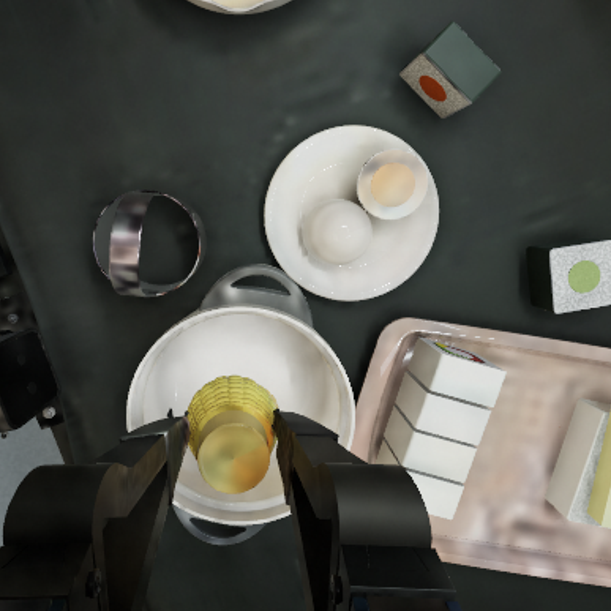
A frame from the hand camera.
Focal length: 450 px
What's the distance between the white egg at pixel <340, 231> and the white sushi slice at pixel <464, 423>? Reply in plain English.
About 12.4 centimeters apart.
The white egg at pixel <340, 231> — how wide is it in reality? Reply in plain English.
3.9 centimeters, roughly.
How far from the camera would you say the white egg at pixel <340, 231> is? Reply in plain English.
It's 23.9 centimeters away.
